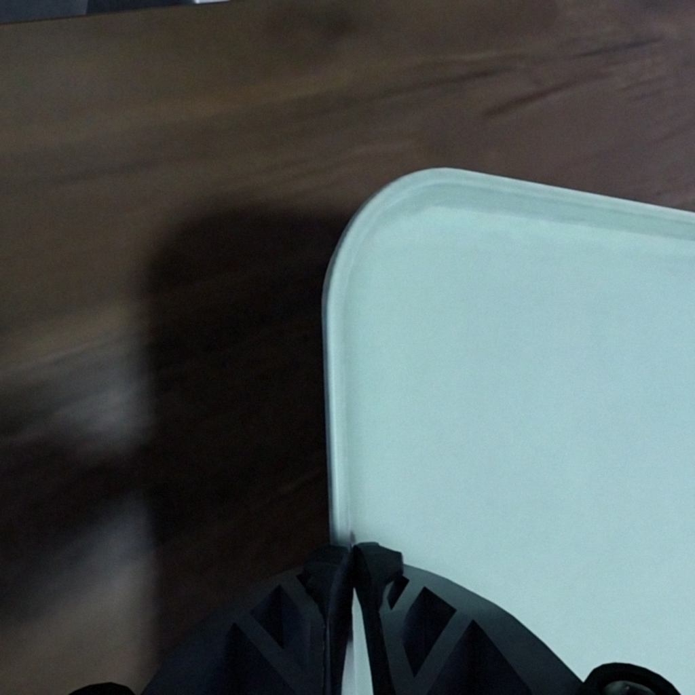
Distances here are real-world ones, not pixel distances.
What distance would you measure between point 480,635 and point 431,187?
0.09m

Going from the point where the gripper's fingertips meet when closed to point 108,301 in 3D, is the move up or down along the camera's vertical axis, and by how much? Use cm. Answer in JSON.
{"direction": "up", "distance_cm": 6.2}

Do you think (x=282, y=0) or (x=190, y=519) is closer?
(x=190, y=519)

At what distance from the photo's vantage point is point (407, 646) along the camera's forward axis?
7.6 centimetres

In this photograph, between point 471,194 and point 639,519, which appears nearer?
point 471,194

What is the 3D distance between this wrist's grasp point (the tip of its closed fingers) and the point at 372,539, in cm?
1.2

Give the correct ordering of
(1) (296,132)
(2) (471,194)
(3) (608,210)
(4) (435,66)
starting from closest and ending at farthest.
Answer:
(2) (471,194), (3) (608,210), (1) (296,132), (4) (435,66)

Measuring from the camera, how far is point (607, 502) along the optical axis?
16.2 centimetres

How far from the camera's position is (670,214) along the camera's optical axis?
165mm

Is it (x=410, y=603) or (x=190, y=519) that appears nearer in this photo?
(x=410, y=603)

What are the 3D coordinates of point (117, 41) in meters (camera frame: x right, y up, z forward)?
(-0.073, 0.096, 0.180)

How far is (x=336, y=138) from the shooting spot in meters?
0.22

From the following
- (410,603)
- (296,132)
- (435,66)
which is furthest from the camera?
(435,66)

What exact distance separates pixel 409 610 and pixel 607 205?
119 mm

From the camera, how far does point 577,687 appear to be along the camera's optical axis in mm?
60

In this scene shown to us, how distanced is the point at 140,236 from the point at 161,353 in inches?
1.47

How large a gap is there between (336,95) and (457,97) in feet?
0.20

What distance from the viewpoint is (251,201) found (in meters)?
0.20

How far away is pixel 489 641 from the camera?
69mm

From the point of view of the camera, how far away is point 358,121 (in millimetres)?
222

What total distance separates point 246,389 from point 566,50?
0.24 metres

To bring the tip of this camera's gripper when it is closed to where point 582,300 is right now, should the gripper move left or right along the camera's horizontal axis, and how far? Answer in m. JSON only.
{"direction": "right", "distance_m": 0.068}

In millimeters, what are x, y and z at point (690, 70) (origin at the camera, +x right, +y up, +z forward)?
(205, 166, 340)

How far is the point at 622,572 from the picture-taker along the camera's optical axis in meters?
0.16

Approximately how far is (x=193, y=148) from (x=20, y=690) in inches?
6.63

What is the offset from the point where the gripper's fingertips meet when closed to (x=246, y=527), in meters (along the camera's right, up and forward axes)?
(-0.033, -0.012, 0.075)

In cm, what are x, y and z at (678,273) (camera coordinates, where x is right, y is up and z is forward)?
(10.8, 2.4, 18.7)
